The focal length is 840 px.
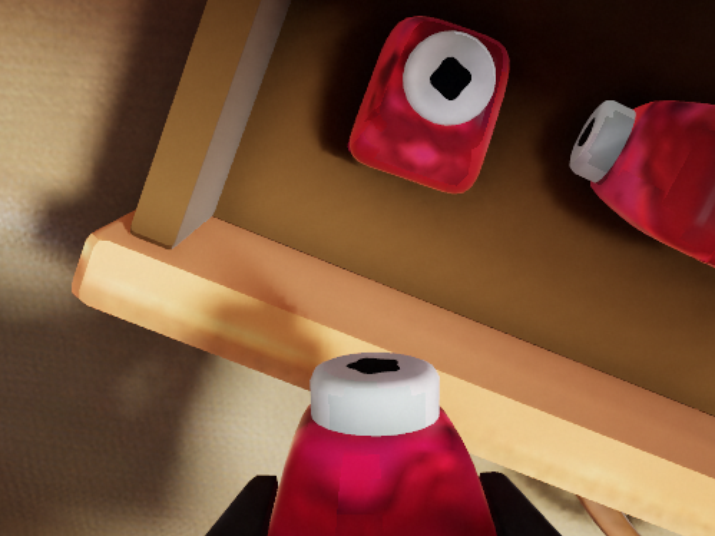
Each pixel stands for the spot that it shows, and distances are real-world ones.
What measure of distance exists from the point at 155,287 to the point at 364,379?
0.054m

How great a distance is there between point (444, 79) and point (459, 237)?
0.047m

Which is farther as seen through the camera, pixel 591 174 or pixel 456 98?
pixel 591 174

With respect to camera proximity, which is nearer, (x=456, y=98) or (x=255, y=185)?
(x=456, y=98)

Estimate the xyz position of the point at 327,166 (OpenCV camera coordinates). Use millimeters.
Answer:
(-6, -21, 178)

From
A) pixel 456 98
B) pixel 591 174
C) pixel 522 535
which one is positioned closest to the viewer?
pixel 522 535

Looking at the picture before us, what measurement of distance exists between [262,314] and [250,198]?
0.159 ft

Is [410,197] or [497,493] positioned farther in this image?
[410,197]

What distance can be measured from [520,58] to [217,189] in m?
0.068

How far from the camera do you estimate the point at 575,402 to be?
0.505ft

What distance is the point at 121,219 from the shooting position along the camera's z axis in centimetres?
15.1

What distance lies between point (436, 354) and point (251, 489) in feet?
0.185

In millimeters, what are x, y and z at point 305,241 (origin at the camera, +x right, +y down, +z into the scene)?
(-11, -6, 181)

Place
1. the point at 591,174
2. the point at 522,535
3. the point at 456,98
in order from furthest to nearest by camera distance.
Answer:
the point at 591,174
the point at 456,98
the point at 522,535

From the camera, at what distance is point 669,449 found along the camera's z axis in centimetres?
14.9

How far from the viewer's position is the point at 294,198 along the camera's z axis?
0.179 m

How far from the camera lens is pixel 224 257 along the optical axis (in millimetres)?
153

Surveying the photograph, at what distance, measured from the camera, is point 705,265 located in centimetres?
18.1

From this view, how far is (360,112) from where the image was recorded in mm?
160

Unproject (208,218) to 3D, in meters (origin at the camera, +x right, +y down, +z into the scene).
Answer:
(-0.031, -0.010, 0.174)

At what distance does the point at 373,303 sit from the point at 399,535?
0.082 metres

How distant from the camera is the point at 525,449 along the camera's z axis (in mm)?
142

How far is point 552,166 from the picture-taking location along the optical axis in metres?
0.177
